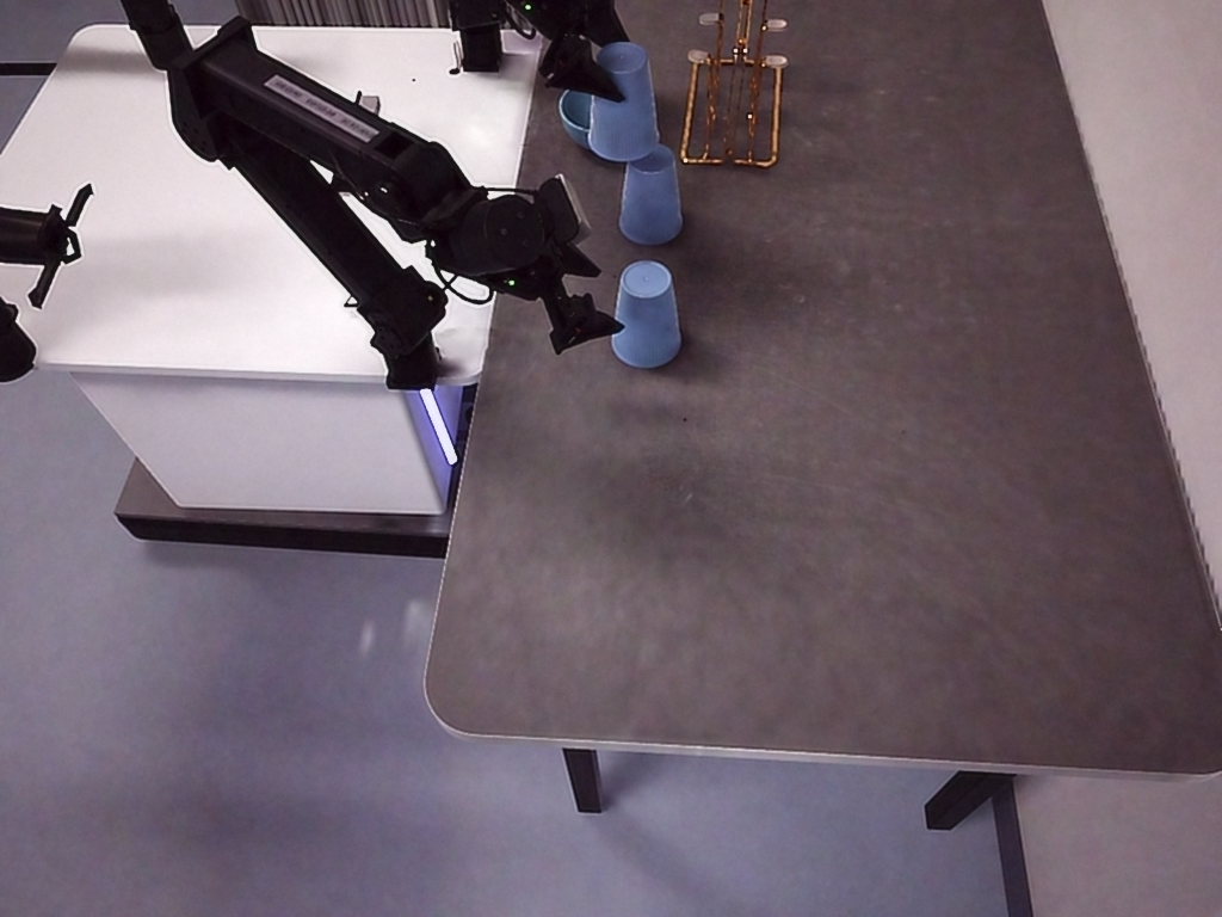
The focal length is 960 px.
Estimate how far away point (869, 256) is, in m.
1.23
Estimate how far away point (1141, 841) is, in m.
1.11
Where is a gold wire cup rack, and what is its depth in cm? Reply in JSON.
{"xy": [696, 54], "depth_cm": 124.0}
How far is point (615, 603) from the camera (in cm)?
98.3
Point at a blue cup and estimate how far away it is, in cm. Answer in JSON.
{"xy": [618, 125], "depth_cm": 108.4}
